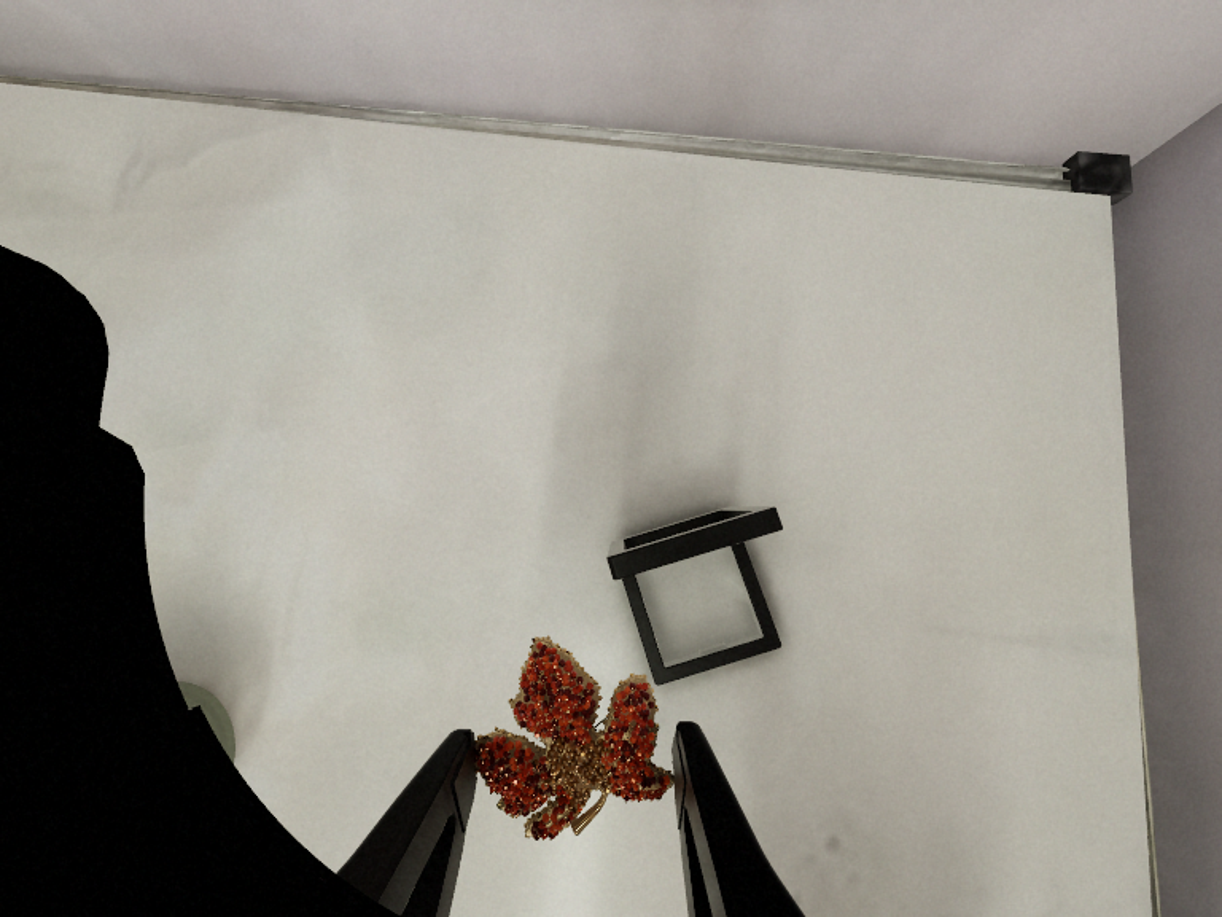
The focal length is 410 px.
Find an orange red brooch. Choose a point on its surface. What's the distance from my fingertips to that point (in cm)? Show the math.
Where the fingertips would meet: pixel (575, 748), depth: about 9.9 cm
Orange red brooch: pixel (559, 709), depth: about 9.4 cm
Ahead = object depth - fingertip depth = 9.4 - 9.9 = -0.5 cm
Right of the fingertips: about -0.3 cm
Down from the fingertips: about -1.2 cm
Total distance = sqrt(ahead^2 + right^2 + down^2) = sqrt((-0.5)^2 + (-0.3)^2 + (-1.2)^2) = 1.3 cm
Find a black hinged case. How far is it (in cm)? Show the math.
Location: (691, 585)
Edge pixels: (687, 519), (731, 663)
Size in pixels = sqrt((731 - 687)^2 + (663 - 519)^2) = 151 px
True size: about 7.9 cm
Distance = focal length * true size / size in pixels = 410 * 7.9 / 151 = 21.5 cm
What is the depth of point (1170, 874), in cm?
23.6
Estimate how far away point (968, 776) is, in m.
0.212
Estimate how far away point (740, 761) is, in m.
0.216
